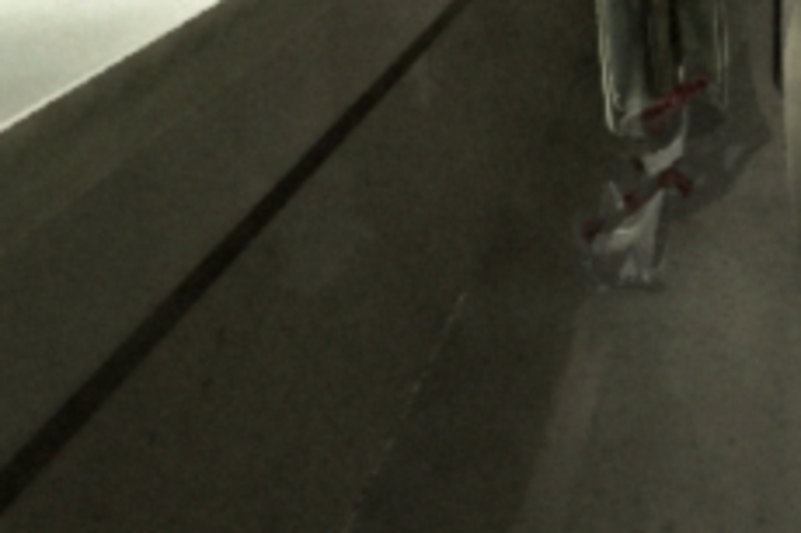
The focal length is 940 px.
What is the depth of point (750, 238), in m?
0.404
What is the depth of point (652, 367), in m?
0.336
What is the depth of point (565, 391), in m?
0.330
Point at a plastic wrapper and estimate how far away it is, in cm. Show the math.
Location: (691, 168)
Edges: (595, 288), (748, 63)
Apparent span = √((748 − 595)² + (288 − 63)²) = 272 px
Physical span ≈ 11.4 cm
Distance from the camera = focal length × physical span / apparent span = 940 × 11.4 / 272 = 39.4 cm
